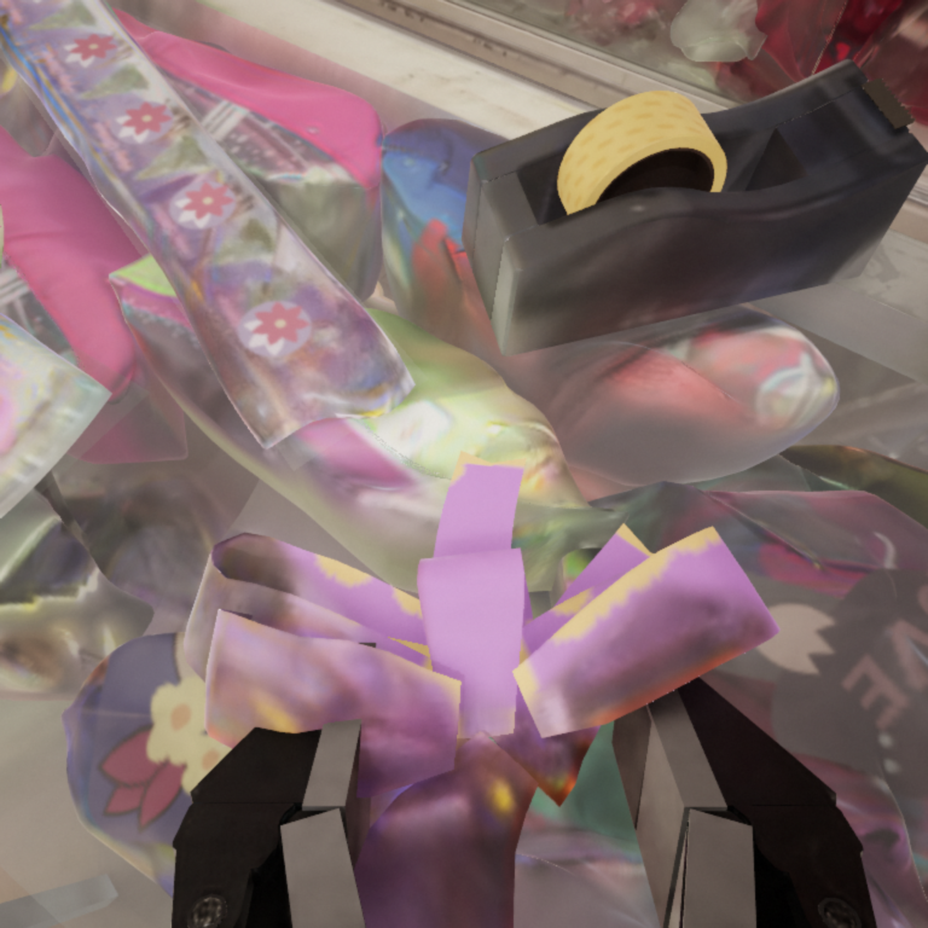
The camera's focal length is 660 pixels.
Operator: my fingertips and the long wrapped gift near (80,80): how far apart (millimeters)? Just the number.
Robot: 309
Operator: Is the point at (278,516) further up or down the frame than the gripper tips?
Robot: up
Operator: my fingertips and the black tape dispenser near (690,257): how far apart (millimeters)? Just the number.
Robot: 157
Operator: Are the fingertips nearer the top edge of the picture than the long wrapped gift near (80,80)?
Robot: no
